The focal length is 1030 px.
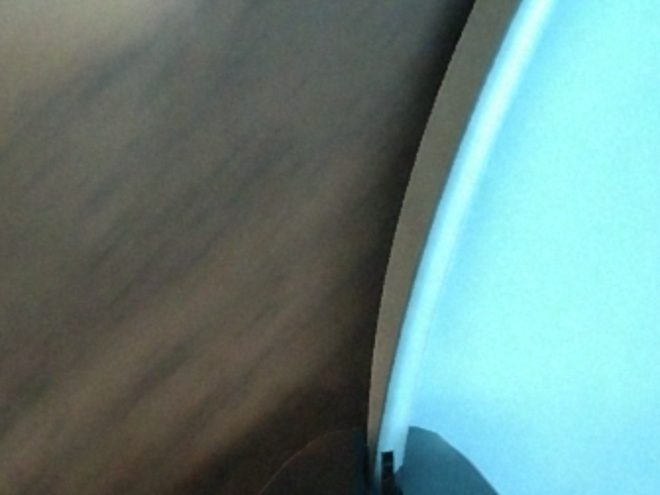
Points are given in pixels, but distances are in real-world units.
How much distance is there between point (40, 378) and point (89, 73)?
0.094 ft

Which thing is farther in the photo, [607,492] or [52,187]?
[607,492]

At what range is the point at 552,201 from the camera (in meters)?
0.09

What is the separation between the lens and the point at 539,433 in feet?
0.34

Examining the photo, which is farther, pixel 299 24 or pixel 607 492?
pixel 607 492

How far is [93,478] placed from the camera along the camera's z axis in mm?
102

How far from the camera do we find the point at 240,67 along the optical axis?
0.09m

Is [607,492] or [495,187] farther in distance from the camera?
[607,492]

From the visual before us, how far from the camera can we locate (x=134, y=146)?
89 millimetres

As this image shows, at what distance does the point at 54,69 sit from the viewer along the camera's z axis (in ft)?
0.28

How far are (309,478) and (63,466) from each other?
0.04 m

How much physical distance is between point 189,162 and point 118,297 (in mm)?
14

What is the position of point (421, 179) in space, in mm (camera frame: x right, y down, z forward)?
(6, -5, 72)

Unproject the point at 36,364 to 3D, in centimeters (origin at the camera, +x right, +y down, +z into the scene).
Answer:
(-2.6, 1.1, 9.5)

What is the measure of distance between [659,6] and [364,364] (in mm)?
47

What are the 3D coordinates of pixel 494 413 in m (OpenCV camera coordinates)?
(0.016, 0.016, 0.098)

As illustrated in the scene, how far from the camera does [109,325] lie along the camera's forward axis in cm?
9.6

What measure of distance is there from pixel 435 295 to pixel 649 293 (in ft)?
0.14

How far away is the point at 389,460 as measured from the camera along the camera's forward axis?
0.07 metres

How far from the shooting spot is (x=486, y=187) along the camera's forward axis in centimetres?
8.7
